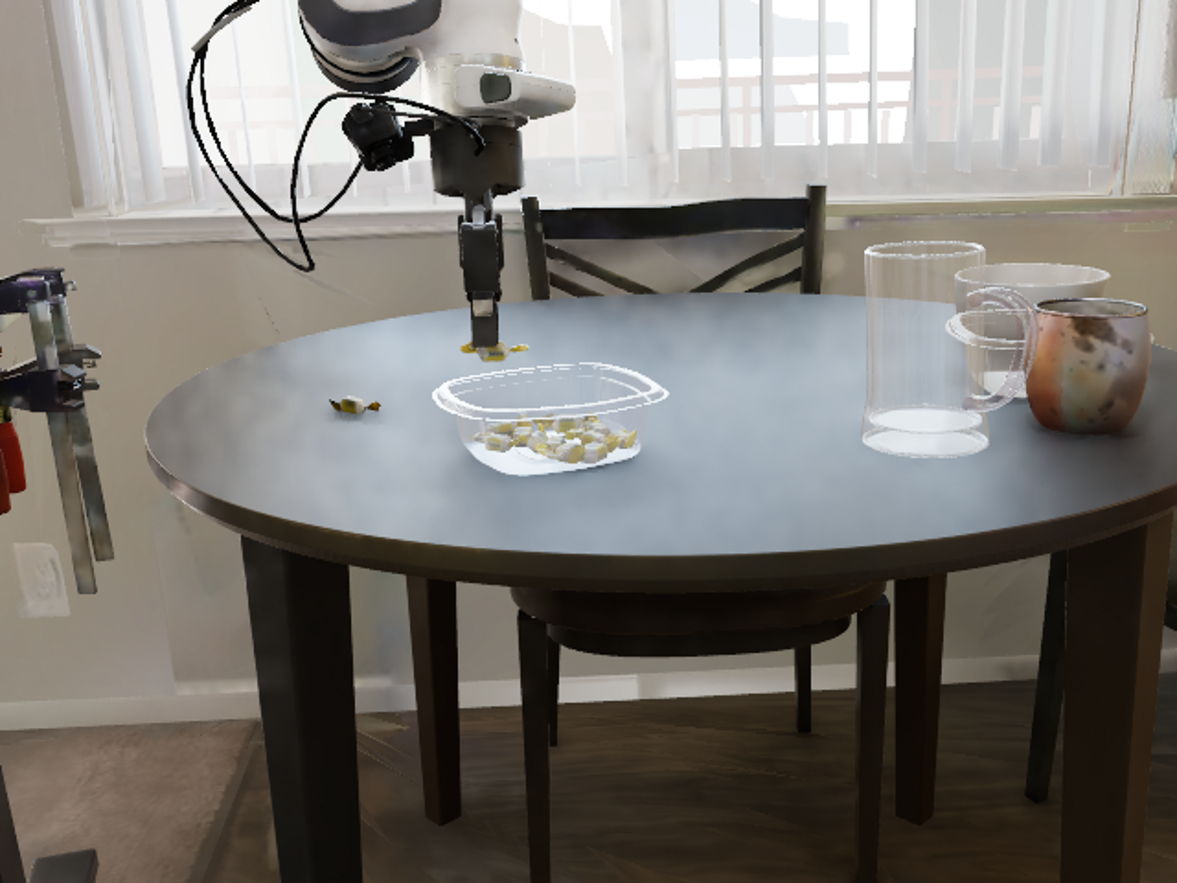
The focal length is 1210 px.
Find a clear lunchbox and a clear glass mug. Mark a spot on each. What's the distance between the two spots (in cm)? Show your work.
Clear lunchbox: pixel (578, 436), depth: about 92.2 cm
Clear glass mug: pixel (924, 326), depth: about 91.7 cm
Gap in the image plane: about 27.5 cm
Depth gap = 92.2 - 91.7 = 0.5 cm
Total distance = sqrt(gap in the image plane^2 + depth gap^2) = sqrt(27.5^2 + 0.5^2) = 27.5 cm
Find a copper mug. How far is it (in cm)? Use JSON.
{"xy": [1085, 344], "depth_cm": 95.7}
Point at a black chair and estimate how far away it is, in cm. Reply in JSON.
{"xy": [569, 620], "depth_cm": 147.3}
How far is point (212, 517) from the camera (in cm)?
91.9
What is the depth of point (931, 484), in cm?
87.9
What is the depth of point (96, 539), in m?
1.254
